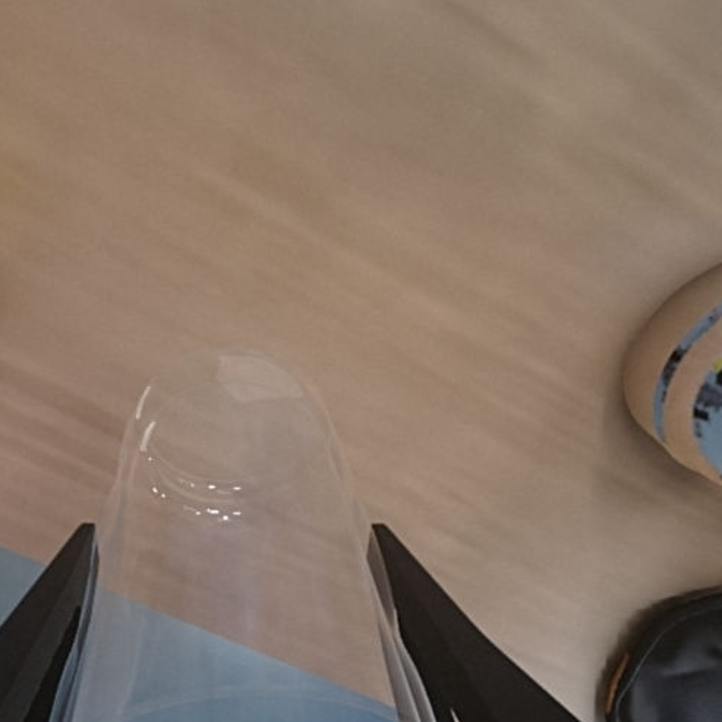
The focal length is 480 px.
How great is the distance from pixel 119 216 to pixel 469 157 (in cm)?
11.4

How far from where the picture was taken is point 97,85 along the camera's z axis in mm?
110

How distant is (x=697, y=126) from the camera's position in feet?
0.559

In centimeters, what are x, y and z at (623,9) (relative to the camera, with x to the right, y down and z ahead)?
(7.1, -10.3, 14.3)

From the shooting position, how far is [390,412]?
0.207 metres

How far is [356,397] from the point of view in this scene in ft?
0.654

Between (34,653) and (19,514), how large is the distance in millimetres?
148

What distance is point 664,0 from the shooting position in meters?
0.145

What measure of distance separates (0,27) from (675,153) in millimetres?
210

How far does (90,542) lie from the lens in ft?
0.352

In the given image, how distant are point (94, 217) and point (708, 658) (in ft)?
1.052

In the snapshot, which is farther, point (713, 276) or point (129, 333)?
point (713, 276)

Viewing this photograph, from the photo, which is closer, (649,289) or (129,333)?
(129,333)

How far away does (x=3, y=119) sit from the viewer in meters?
0.107

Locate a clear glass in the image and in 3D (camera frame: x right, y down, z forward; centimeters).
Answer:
[226, 539], at (-2.7, 3.0, 9.5)

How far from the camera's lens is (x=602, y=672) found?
33.0 cm

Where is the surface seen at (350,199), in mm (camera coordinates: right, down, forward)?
(-6, -54, 153)
